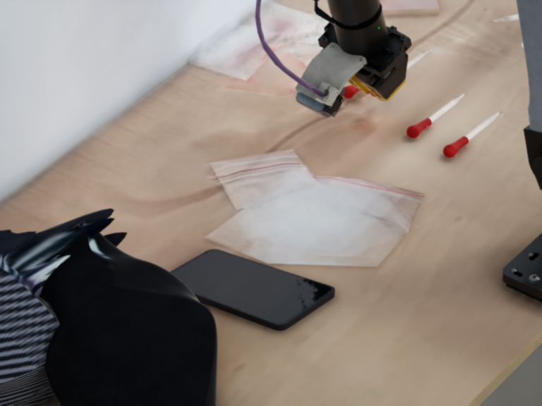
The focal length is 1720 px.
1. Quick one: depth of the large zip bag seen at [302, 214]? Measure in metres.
Roughly 1.89 m.
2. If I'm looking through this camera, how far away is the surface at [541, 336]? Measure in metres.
The surface at [541, 336] sits about 1.74 m away.
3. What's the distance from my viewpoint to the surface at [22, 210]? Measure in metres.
1.91 m, roughly.
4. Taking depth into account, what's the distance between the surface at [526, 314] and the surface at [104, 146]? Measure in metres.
I'd say 0.55 m.
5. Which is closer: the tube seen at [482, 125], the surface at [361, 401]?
The surface at [361, 401], it seems.
